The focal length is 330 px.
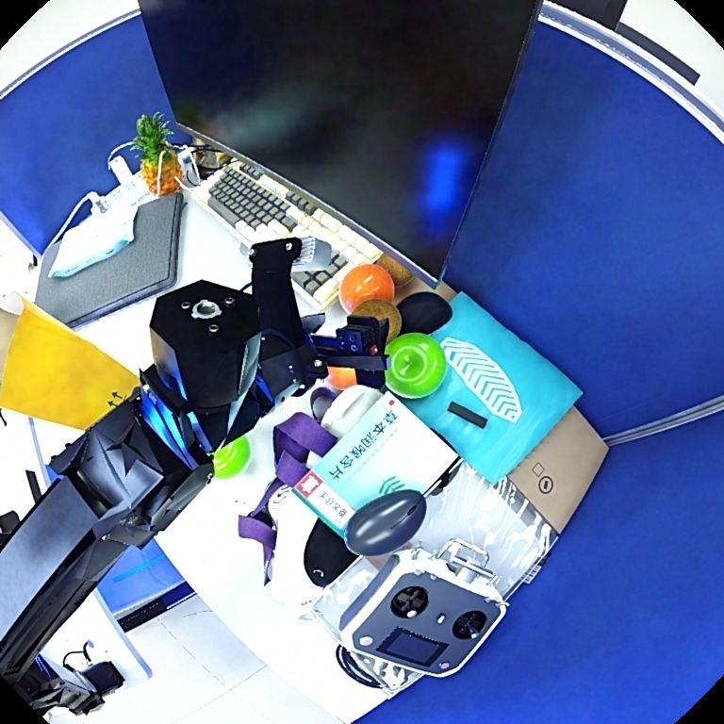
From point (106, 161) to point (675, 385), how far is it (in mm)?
1172

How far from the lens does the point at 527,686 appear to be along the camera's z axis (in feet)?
0.570

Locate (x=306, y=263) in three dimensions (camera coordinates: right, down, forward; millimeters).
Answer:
(-39, -70, 225)

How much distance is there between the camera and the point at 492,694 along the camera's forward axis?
0.194 meters

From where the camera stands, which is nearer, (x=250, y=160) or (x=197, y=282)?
(x=197, y=282)

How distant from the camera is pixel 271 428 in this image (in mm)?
440

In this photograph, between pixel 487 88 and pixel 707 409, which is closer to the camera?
pixel 487 88

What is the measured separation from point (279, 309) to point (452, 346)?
0.254 m

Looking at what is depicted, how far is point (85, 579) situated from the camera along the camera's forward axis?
0.111 meters

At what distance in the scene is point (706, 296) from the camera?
0.601 feet

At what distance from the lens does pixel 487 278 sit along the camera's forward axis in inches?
16.96

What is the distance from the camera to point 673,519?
0.633 ft

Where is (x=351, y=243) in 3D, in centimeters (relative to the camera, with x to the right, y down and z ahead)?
(-1.7, -18.4, 49.0)

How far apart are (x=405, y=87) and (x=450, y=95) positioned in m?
0.036

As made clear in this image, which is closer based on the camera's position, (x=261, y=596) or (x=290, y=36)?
(x=290, y=36)

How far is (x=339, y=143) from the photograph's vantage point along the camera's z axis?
264 mm

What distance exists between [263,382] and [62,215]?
0.855 meters
